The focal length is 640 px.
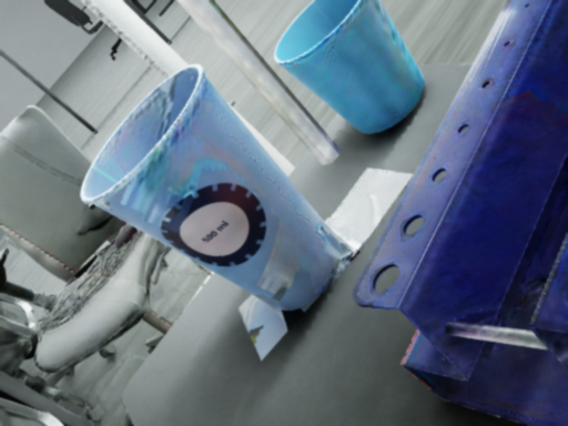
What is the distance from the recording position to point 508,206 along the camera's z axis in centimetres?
22.9

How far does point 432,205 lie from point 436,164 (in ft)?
0.066

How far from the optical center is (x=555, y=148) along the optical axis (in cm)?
24.8

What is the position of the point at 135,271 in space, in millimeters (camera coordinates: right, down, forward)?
(-462, 182, 1991)

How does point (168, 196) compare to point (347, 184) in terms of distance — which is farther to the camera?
point (347, 184)

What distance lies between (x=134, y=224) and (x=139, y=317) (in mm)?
1639

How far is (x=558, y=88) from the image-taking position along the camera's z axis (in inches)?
9.70

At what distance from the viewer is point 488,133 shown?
0.219 metres

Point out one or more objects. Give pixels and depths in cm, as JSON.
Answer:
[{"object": "blue cup", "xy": [210, 196], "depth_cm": 31.0}]

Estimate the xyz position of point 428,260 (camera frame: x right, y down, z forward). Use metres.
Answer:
(0.046, 0.015, 0.202)

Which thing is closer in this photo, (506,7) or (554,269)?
(554,269)

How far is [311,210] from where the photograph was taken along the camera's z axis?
0.362 m

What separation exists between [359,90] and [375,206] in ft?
0.252

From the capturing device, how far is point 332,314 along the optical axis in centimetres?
34.9

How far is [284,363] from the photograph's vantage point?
1.150 ft

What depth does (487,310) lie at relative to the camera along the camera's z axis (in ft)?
0.737

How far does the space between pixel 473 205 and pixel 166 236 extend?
165mm

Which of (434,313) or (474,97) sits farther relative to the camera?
(474,97)
